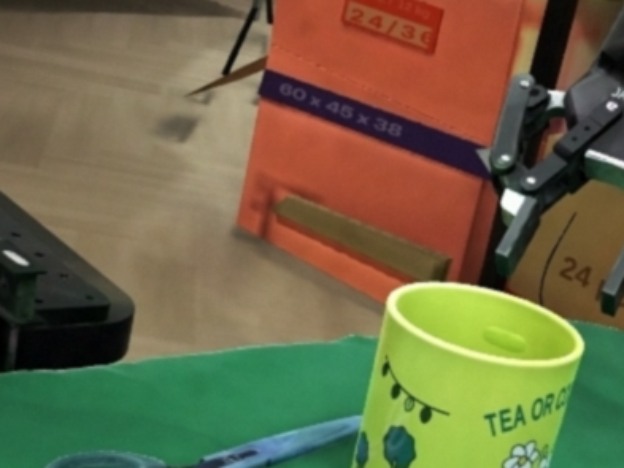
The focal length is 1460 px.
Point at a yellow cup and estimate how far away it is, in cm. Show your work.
Position in the image: (448, 440)
Edges: (367, 400), (553, 446)
Size in the image = √((553 − 367)² + (446 − 400)²) = 192 px
Actual size ≈ 8.1 cm
Distance from the camera = focal length × actual size / size in the image = 1460 × 8.1 / 192 = 61.6 cm
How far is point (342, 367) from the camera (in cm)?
77.5
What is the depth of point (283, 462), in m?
0.660
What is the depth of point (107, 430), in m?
0.654
